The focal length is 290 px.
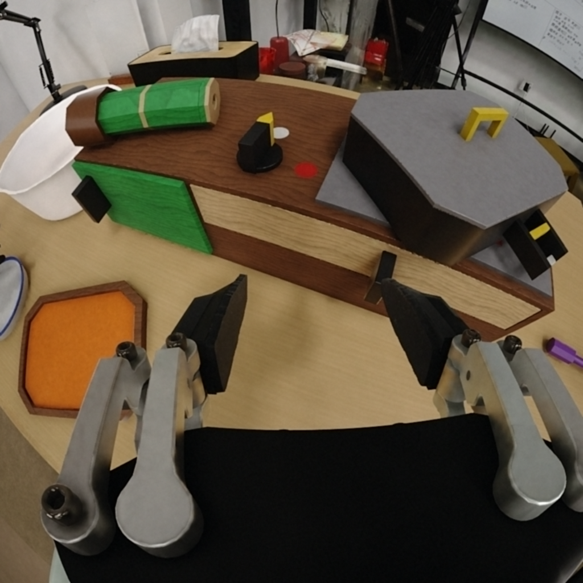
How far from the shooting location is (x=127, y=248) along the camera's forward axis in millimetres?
291

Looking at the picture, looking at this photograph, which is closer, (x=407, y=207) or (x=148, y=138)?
(x=407, y=207)

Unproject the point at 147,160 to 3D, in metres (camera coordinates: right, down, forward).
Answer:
(-0.112, -0.102, 0.192)

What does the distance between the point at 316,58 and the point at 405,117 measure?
0.83m

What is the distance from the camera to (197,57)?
1.128 ft

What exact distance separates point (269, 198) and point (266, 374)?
0.14 metres

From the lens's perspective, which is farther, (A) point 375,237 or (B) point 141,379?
(A) point 375,237

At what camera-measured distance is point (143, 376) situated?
0.06m

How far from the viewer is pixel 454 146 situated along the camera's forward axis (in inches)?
5.33

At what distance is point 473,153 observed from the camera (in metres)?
0.13

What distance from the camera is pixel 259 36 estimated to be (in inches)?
26.96

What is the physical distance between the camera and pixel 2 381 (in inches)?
8.73

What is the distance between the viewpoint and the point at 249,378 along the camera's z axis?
0.24 m

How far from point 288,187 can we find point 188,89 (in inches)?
4.45

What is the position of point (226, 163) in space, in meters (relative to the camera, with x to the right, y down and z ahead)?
(-0.045, -0.090, 0.187)

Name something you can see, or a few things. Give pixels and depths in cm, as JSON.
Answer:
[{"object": "cap", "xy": [86, 124], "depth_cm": 16.9}, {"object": "pan", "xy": [411, 206], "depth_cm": 13.4}, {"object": "black desk lamp", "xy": [64, 96], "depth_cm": 43.8}, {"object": "lid", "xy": [455, 173], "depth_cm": 12.5}, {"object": "tissue box", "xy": [232, 48], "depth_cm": 36.5}, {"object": "green octagonal cylinder", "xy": [189, 102], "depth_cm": 17.6}]

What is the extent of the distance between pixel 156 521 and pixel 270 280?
0.25 metres

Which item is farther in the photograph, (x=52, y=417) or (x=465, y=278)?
(x=52, y=417)
